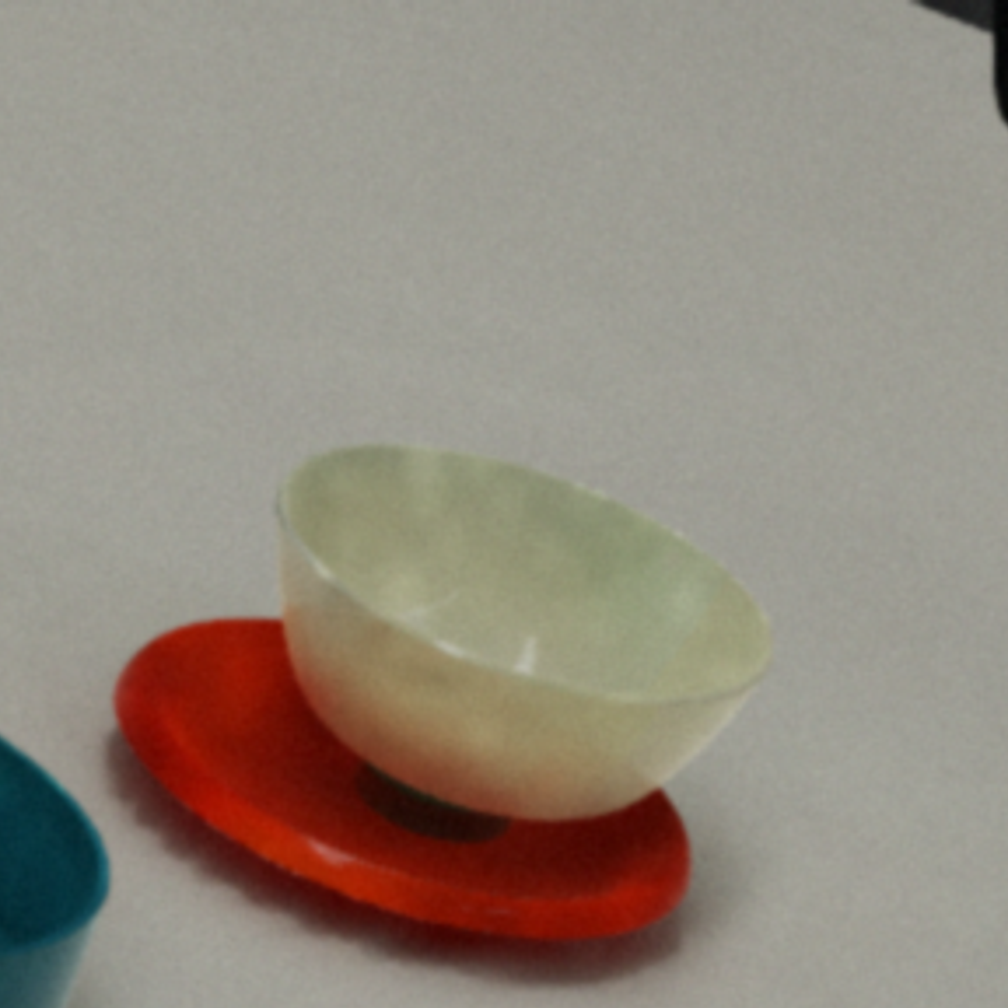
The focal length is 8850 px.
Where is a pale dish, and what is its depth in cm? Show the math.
Pixel: (393, 575)
Edges: (287, 644), (772, 644)
Apparent size = 772 - 287 = 485 px
Actual size ~ 7.8 cm
Distance from the camera = focal length * actual size / apparent size = 8850 * 7.8 / 485 = 142.3 cm
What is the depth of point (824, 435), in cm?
161.8
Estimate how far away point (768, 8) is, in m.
1.85
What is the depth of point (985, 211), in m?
1.77
